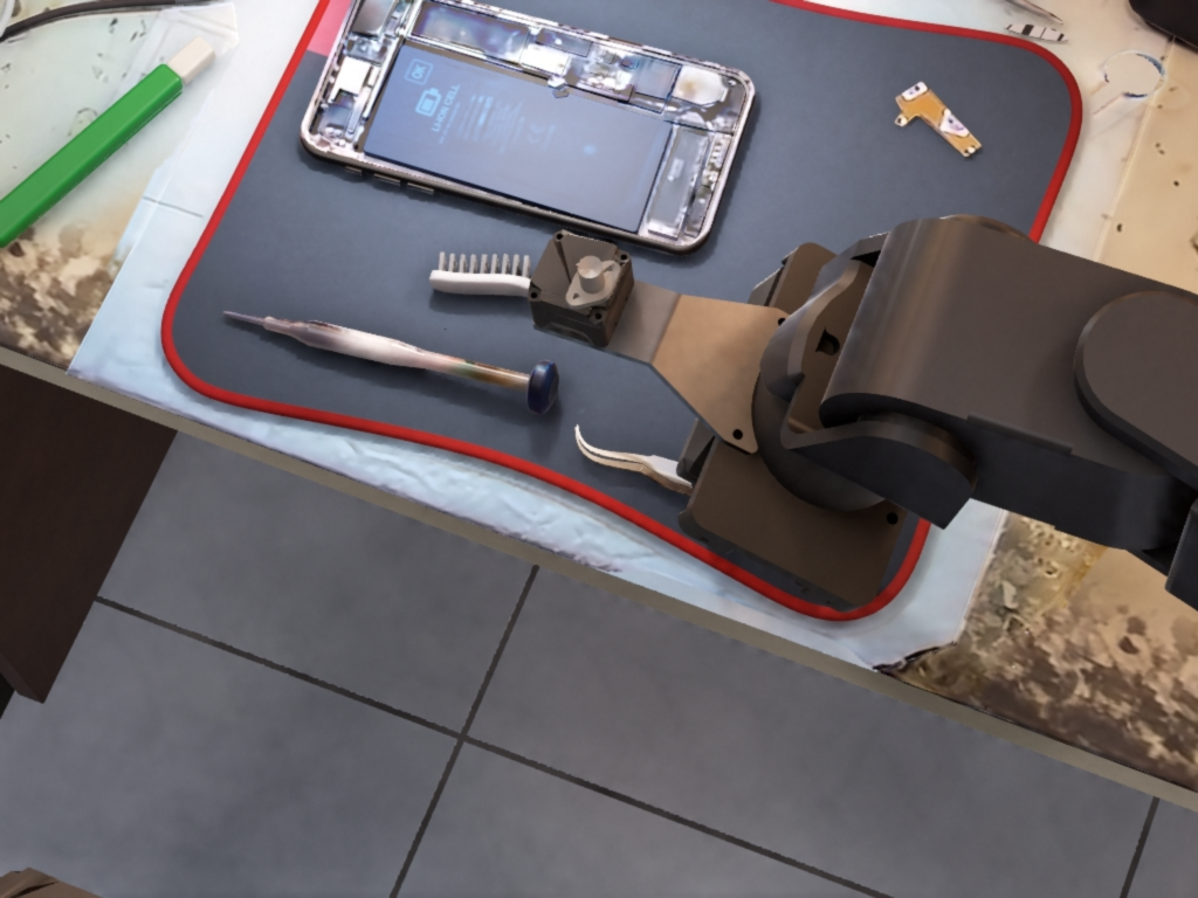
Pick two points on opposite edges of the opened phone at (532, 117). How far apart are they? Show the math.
Physical span: about 15.8 cm
Endpoints: (325, 65), (732, 169)
Span in the image = sqrt((732 - 325)^2 + (169 - 65)^2) = 420 px
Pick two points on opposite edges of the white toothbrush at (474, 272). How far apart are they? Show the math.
Physical span: about 3.5 cm
Endpoints: (431, 271), (528, 275)
Span in the image = sqrt((528 - 431)^2 + (275 - 271)^2) = 97 px
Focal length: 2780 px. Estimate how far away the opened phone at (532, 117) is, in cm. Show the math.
Depth = focal length * physical span / span in the image = 2780 * 15.8 / 420 = 104.6 cm
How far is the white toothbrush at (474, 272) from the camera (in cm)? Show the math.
Depth = focal length * physical span / span in the image = 2780 * 3.5 / 97 = 100.3 cm
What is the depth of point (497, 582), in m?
1.718
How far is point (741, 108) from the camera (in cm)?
101.5
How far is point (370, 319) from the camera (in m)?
0.994
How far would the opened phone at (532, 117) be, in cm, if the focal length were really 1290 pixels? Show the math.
Depth = focal length * physical span / span in the image = 1290 * 15.8 / 420 = 48.5 cm
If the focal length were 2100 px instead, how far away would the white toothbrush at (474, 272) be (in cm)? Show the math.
Depth = focal length * physical span / span in the image = 2100 * 3.5 / 97 = 75.8 cm
